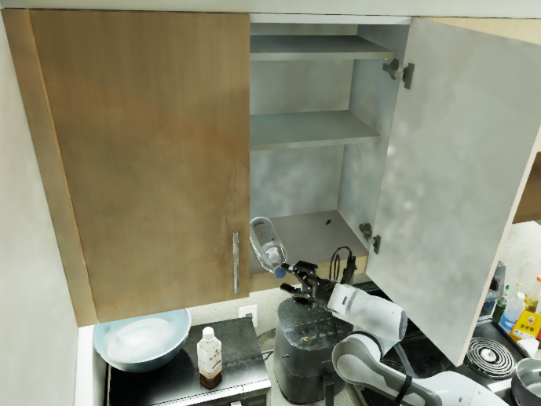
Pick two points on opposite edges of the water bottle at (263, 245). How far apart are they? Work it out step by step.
Actual size: about 8.2 cm
Opposite edges: (254, 250), (279, 238)
Size in pixels = sqrt((279 - 254)^2 + (250 - 238)^2) = 28 px
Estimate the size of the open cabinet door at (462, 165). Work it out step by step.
Actual size: about 76.0 cm
Opposite edges: (425, 335), (492, 33)
Size in pixels = sqrt((492 - 425)^2 + (335 - 33)^2) = 309 px
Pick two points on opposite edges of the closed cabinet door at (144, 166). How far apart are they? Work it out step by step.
Actual size: about 40.3 cm
Opposite edges: (63, 166), (249, 166)
Size in pixels = 249 - 63 = 186 px
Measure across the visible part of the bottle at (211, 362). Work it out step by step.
Actual size: about 6.9 cm
Opposite edges: (198, 363), (221, 362)
Size in pixels = sqrt((221 - 198)^2 + (363 - 362)^2) = 23 px
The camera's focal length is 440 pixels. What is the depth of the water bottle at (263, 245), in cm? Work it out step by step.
Distance from the camera = focal length * actual size / size in pixels = 440 * 8.2 / 28 = 128.9 cm
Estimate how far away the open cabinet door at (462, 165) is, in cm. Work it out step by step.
Distance from the camera = focal length * actual size / size in pixels = 440 * 76.0 / 309 = 108.2 cm
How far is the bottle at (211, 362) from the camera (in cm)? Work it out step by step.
Distance from the camera = focal length * actual size / size in pixels = 440 * 6.9 / 23 = 132.0 cm
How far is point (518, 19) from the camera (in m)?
1.127
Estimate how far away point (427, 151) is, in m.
1.079
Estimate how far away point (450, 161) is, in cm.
101.8
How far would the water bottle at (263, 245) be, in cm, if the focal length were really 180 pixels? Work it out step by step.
Distance from the camera = focal length * actual size / size in pixels = 180 * 8.2 / 28 = 52.7 cm
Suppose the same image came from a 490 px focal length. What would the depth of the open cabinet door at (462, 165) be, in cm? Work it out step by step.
Distance from the camera = focal length * actual size / size in pixels = 490 * 76.0 / 309 = 120.5 cm
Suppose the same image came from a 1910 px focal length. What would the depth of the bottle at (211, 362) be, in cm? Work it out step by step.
Distance from the camera = focal length * actual size / size in pixels = 1910 * 6.9 / 23 = 573.0 cm
